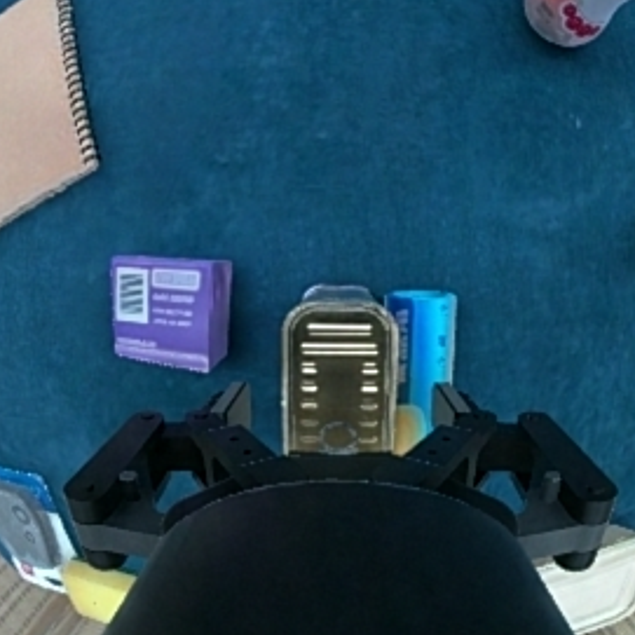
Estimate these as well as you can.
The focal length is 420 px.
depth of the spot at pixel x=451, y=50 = 24 centimeters
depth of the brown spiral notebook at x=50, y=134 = 26 centimeters
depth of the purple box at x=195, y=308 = 24 centimeters
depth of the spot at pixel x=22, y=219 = 28 centimeters
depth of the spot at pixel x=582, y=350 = 28 centimeters
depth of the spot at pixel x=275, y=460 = 10 centimeters
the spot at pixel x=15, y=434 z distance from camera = 32 centimeters
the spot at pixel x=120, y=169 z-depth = 27 centimeters
